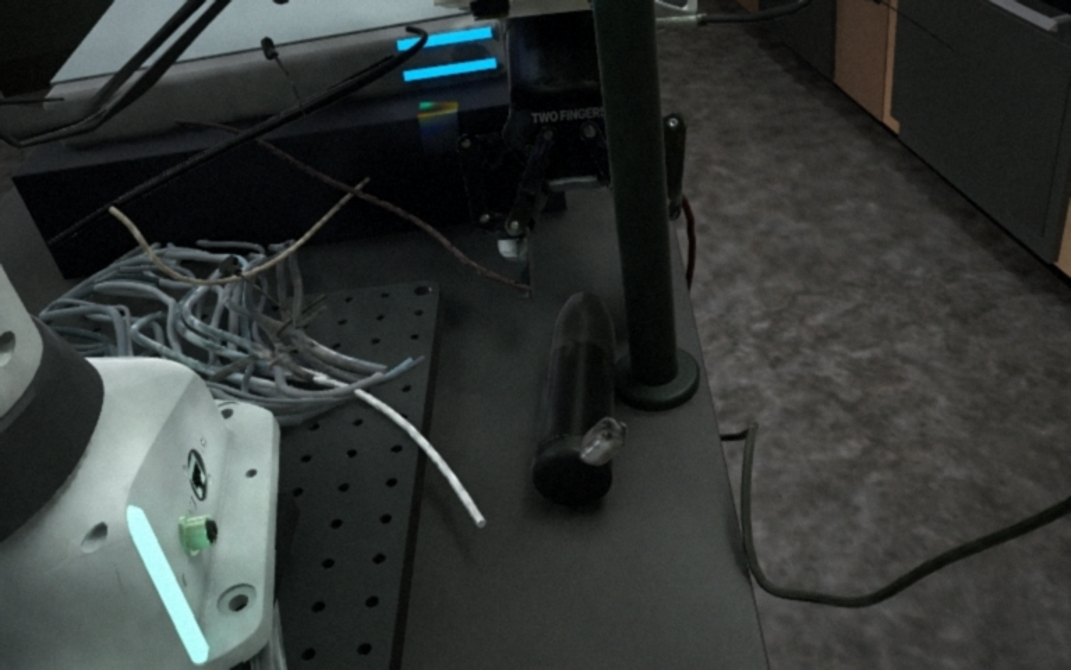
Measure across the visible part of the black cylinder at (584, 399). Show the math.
Actual size ≈ 3.8 cm
Edge pixels: (542, 394), (613, 404)
Size in the image = √((613 − 542)² + (404 − 394)²) = 72 px
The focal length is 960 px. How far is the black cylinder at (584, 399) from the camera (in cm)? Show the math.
Depth = focal length × actual size / size in the image = 960 × 3.8 / 72 = 50.7 cm
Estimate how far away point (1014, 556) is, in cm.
157.8
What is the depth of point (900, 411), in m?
1.888
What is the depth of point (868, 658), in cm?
147.1
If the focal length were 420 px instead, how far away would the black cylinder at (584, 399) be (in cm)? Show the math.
Depth = focal length × actual size / size in the image = 420 × 3.8 / 72 = 22.2 cm
